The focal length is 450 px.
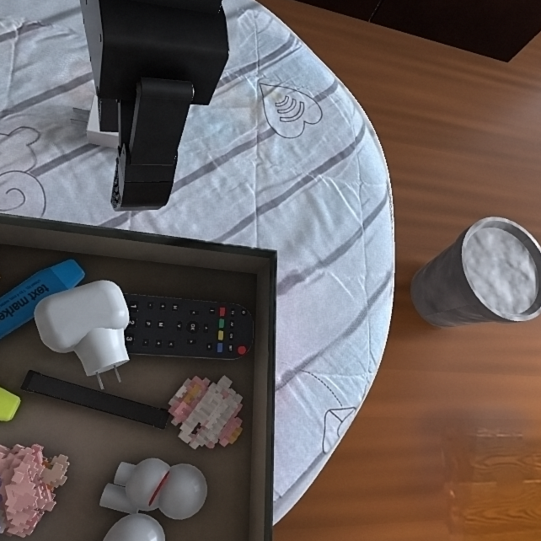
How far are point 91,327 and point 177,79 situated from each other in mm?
175

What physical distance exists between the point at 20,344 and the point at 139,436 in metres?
0.110

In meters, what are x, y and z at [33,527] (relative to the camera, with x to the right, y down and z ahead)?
(-0.149, 0.161, 0.288)

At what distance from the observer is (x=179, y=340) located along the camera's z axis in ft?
1.158

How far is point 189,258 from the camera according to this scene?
372mm

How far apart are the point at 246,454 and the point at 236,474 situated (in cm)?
1.6

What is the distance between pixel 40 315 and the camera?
0.980ft

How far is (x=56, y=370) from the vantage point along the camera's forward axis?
0.339 m

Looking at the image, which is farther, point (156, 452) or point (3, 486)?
point (156, 452)

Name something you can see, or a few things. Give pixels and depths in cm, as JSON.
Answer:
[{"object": "black strip", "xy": [79, 394], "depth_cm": 33.0}, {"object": "white figurine", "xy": [144, 535], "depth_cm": 29.3}, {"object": "black remote control", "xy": [175, 322], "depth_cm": 35.6}, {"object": "white plug-in appliance", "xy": [101, 302], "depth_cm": 30.9}]

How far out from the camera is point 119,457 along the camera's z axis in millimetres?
333

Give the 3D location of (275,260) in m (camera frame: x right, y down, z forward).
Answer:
(0.004, -0.007, 0.349)

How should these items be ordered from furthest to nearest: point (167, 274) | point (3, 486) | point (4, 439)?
point (167, 274) → point (4, 439) → point (3, 486)

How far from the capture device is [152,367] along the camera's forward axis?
0.357m

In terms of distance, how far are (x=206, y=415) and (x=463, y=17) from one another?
169.2 centimetres

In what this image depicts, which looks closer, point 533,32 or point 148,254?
point 148,254

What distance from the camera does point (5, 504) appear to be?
0.282 metres

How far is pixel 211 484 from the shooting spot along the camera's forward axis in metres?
0.343
